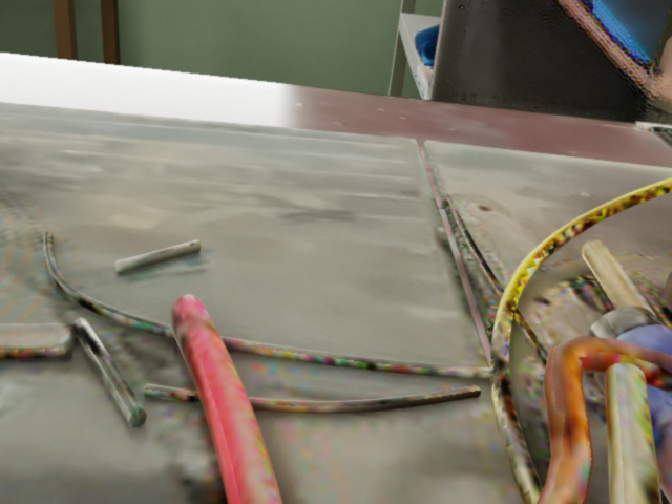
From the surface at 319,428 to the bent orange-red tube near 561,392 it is 0.055 m.
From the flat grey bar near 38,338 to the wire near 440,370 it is 0.097 m.
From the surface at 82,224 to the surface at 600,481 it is 0.169 m.
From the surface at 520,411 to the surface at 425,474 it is 0.034 m.
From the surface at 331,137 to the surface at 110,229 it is 0.138 m.
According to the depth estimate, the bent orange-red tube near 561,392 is 0.114 m from the camera.
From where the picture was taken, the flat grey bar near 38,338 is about 0.159 m away.
